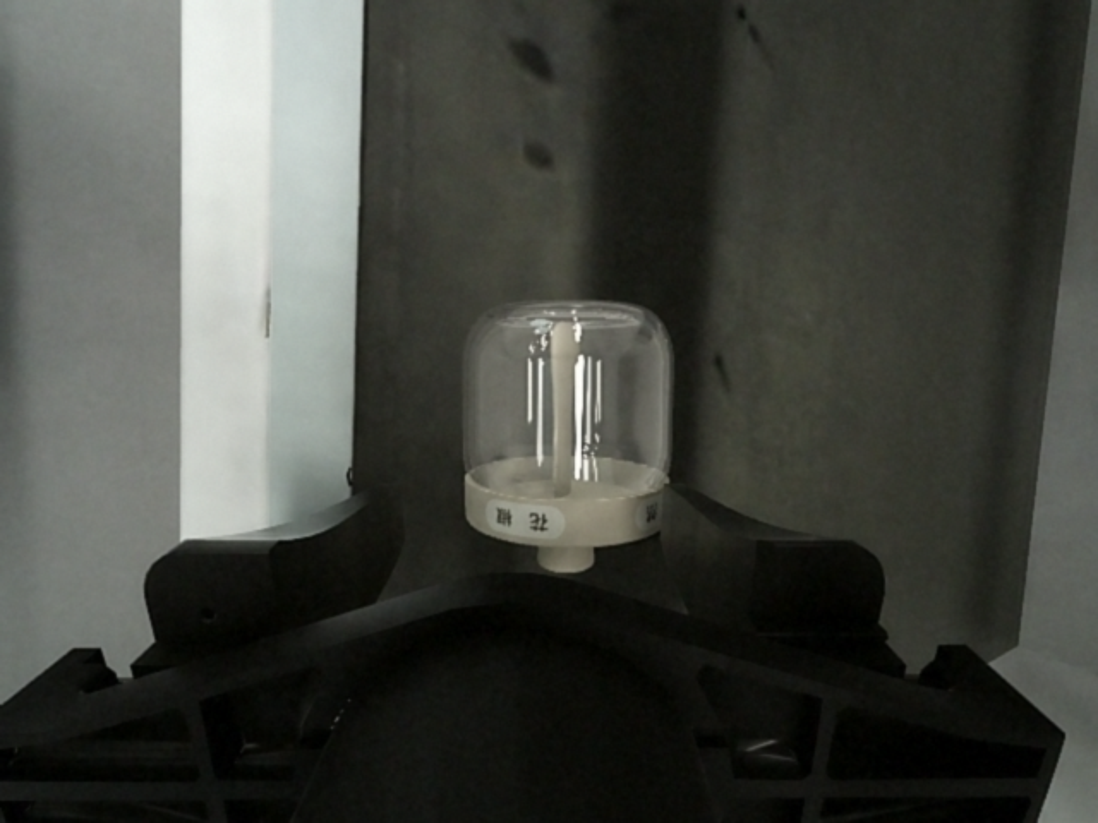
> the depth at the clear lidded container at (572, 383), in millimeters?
156 mm from the camera.
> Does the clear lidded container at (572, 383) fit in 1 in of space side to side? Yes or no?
no
